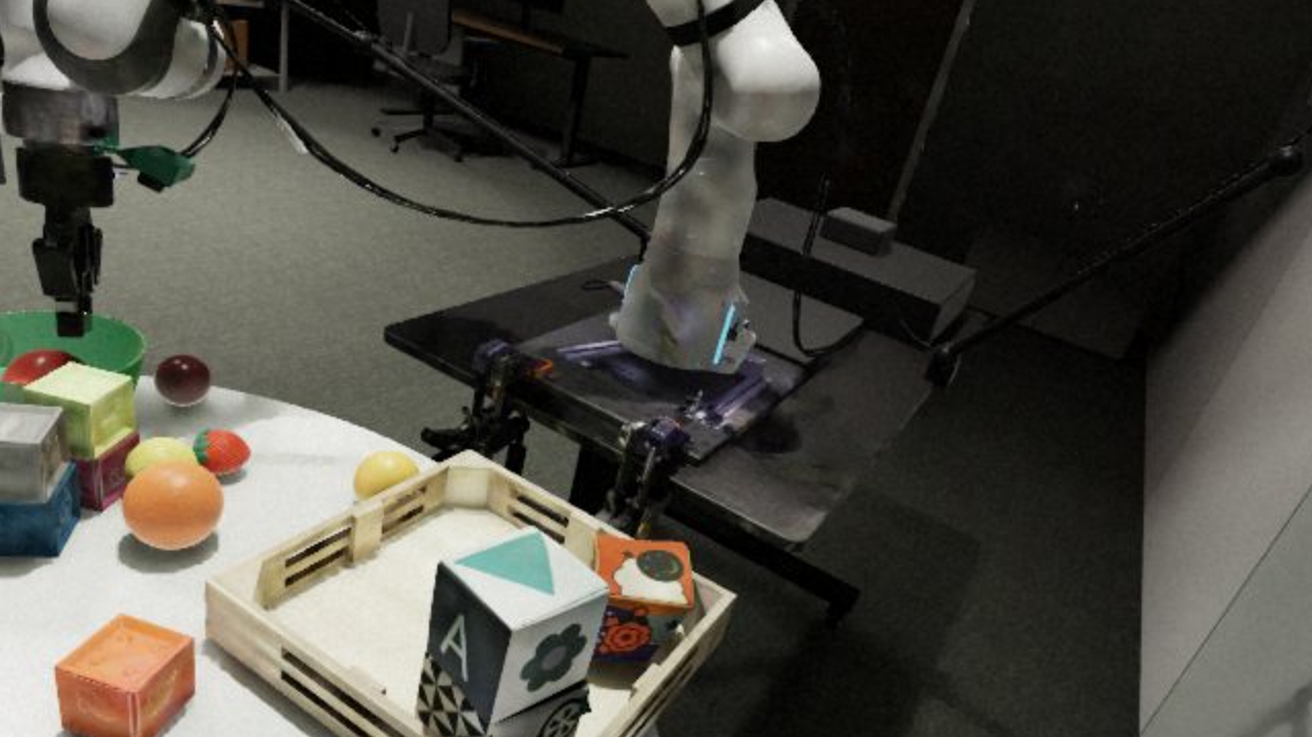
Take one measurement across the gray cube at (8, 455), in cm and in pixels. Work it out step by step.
Actual span ~ 7.3 cm
Edges: (7, 500), (11, 404)
Span in pixels = sqrt((11 - 7)**2 + (500 - 404)**2) = 96 px
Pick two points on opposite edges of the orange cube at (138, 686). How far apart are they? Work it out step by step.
Actual span ~ 8.2 cm
Edges: (62, 661), (186, 702)
Span in pixels = sqrt((186 - 62)**2 + (702 - 661)**2) = 131 px
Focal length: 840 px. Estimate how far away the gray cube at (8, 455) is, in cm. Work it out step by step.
Distance = focal length * actual span / span in pixels = 840 * 7.3 / 96 = 63.9 cm
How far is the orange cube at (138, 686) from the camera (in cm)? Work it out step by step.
Distance = focal length * actual span / span in pixels = 840 * 8.2 / 131 = 52.6 cm
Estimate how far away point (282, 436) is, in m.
0.866
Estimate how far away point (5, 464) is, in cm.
60.7
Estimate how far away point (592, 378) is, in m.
1.054
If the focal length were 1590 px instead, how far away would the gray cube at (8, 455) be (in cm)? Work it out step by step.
Distance = focal length * actual span / span in pixels = 1590 * 7.3 / 96 = 120.9 cm
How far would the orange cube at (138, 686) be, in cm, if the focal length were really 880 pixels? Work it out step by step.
Distance = focal length * actual span / span in pixels = 880 * 8.2 / 131 = 55.1 cm
